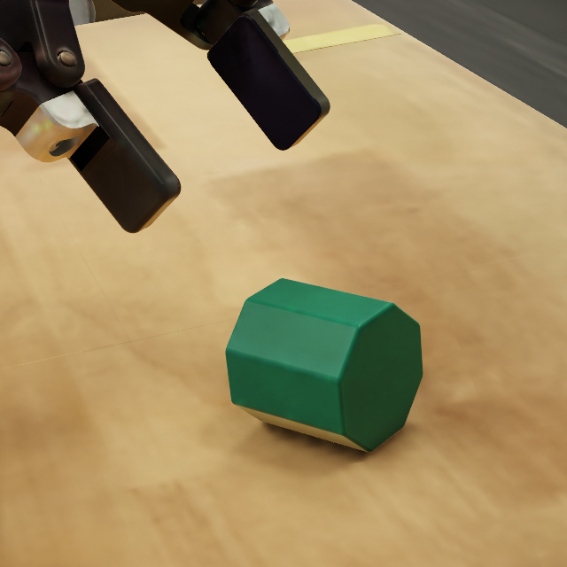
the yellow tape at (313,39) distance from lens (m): 0.803
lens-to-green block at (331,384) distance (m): 0.407
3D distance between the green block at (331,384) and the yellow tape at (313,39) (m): 0.421
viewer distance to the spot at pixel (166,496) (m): 0.415
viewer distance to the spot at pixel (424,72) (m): 0.735
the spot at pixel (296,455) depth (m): 0.428
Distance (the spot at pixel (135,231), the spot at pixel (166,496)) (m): 0.070
